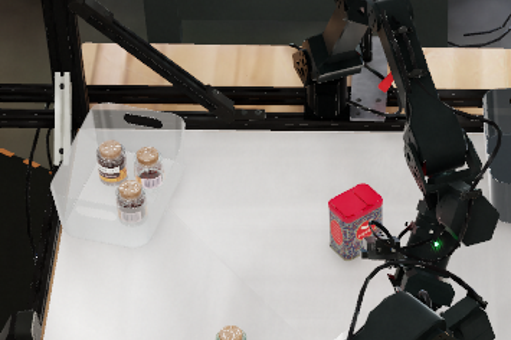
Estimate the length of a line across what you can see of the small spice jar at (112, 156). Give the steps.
True size ~ 6.4 cm
Endpoints: (112, 140), (112, 185)
Apparent size = 185 - 140 = 45 px
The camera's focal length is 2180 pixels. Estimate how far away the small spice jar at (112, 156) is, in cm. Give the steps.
Depth = focal length * true size / apparent size = 2180 * 6.4 / 45 = 310.0 cm
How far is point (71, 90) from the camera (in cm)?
304.9
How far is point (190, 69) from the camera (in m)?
3.206
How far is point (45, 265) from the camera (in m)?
2.898
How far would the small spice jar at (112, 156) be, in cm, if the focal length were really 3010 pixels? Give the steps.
Depth = focal length * true size / apparent size = 3010 * 6.4 / 45 = 428.1 cm
